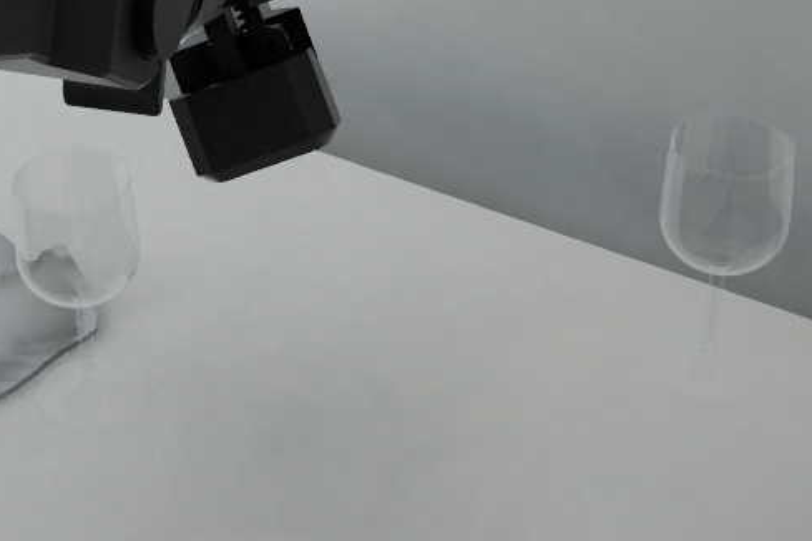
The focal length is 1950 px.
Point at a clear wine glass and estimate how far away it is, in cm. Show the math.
Pixel: (719, 153)
Endpoints: (705, 406), (735, 111)
Apparent size = sqrt((735 - 705)^2 + (406 - 111)^2) = 297 px
Actual size: about 14.1 cm
Distance = focal length * actual size / apparent size = 1950 * 14.1 / 297 = 92.6 cm
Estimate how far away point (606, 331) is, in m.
0.963
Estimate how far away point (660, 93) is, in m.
1.192
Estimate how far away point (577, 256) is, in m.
1.016
